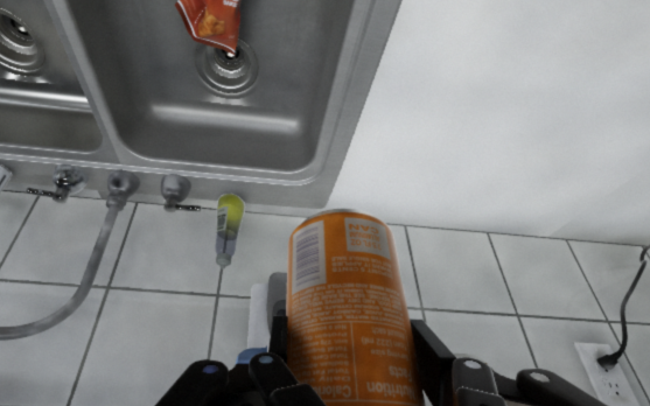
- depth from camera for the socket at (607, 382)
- Depth: 67.7cm.
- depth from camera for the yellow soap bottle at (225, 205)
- Depth: 65.9cm.
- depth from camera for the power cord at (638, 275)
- Depth: 74.3cm.
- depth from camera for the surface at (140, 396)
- Depth: 48.6cm.
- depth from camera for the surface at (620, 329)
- Depth: 76.5cm.
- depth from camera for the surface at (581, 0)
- Depth: 45.1cm.
